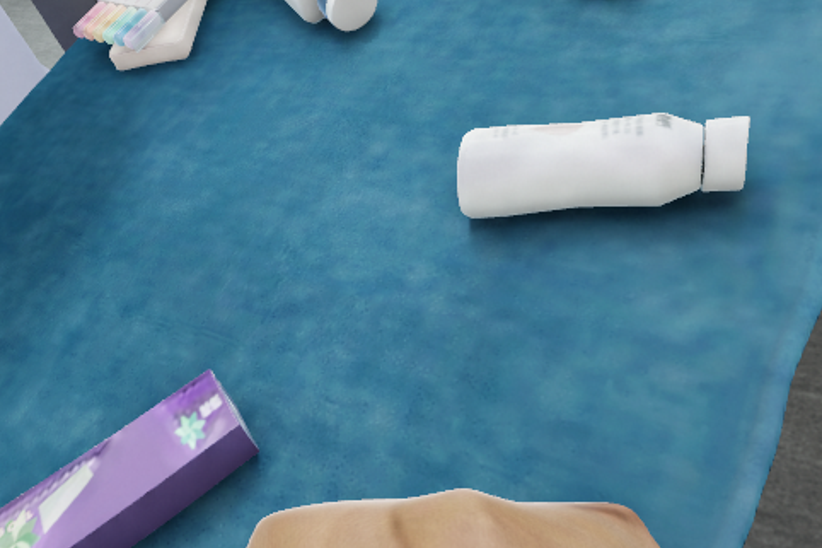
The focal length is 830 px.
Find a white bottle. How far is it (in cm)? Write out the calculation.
Position in the image: (551, 152)
Edges: (577, 123), (583, 206)
Span in the image = √((583 - 577)² + (206 - 123)²) = 83 px
Real span ≈ 4.9 cm
Depth = focal length × real span / span in the image = 830 × 4.9 / 83 = 49.0 cm
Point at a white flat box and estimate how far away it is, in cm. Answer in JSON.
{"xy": [188, 17], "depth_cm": 78.0}
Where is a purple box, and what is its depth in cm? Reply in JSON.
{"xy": [84, 516], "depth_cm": 47.3}
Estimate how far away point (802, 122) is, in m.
0.506
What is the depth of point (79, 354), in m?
0.600
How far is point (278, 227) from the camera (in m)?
0.606
